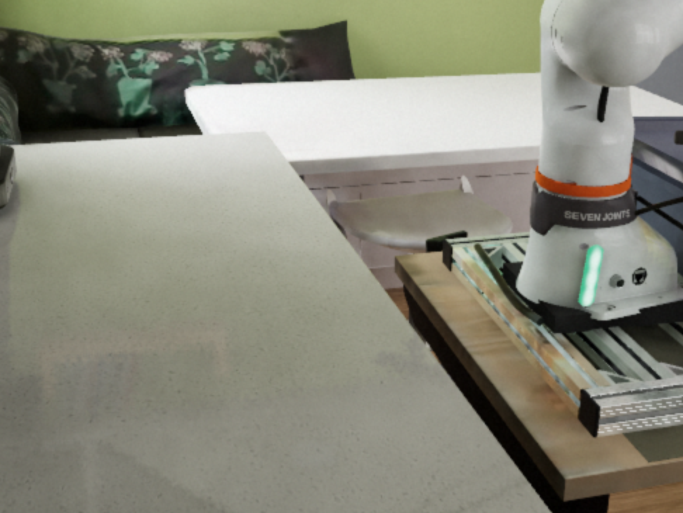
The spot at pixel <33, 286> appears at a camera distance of 95.8 centimeters.
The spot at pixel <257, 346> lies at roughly 84.5 centimeters from the camera.
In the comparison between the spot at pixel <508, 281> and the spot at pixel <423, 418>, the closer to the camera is the spot at pixel <423, 418>.
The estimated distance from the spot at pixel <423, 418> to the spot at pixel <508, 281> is 58.0 centimeters.
